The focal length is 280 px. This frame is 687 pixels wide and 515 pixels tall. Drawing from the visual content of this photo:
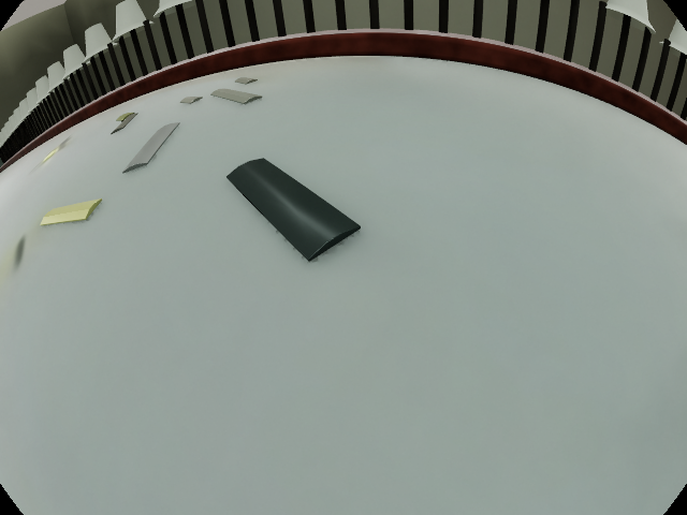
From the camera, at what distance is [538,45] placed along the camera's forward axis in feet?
0.86

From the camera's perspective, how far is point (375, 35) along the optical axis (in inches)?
10.72

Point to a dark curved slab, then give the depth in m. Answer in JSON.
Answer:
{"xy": [279, 194], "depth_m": 0.094}

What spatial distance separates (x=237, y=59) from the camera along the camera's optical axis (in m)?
0.32

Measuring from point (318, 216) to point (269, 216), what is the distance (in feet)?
0.06

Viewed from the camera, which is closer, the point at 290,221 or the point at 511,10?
the point at 290,221

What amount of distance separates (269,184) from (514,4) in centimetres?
44.1

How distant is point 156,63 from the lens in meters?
0.41

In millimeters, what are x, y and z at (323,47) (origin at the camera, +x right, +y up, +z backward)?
(-26, 272, -296)

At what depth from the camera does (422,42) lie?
26.4cm

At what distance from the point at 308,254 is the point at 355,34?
1.125ft

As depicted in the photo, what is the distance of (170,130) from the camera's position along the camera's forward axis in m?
0.17

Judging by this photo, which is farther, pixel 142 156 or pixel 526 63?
pixel 526 63

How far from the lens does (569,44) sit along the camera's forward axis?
0.24 metres

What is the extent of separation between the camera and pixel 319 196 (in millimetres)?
94

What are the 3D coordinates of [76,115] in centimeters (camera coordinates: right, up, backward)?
(-69.7, 37.2, -43.5)

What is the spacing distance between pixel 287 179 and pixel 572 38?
1.579 feet

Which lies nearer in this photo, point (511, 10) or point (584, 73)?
point (584, 73)
